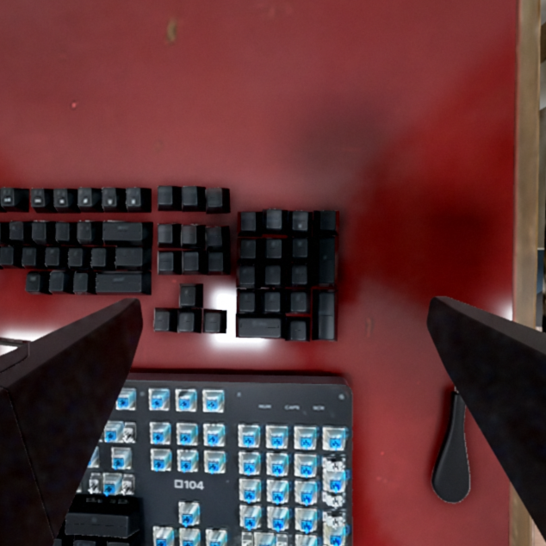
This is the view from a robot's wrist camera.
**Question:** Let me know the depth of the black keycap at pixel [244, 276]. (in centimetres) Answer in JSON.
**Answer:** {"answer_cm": 25.6}

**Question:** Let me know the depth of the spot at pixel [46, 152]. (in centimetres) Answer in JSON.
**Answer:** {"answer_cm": 26.4}

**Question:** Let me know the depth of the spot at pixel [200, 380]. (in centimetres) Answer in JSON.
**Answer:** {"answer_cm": 25.6}

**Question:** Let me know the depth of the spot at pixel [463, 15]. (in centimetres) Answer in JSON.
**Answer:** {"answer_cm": 25.0}

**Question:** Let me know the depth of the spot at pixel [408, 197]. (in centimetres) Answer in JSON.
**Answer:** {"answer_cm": 25.9}

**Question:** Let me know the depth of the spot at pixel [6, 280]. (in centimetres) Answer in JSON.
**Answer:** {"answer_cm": 27.1}

